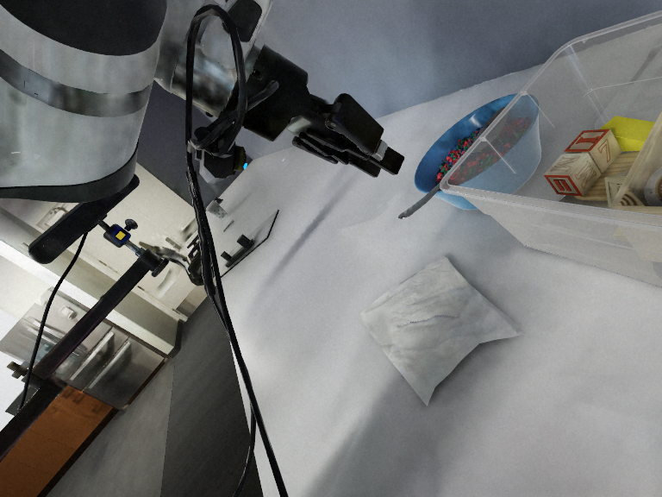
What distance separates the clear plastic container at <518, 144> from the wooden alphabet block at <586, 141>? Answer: roughly 6.4 cm
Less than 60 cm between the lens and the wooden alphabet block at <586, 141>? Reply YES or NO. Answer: YES
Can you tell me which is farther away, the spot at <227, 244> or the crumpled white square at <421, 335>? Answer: the spot at <227, 244>
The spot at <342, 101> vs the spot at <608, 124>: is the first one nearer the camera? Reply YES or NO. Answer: YES
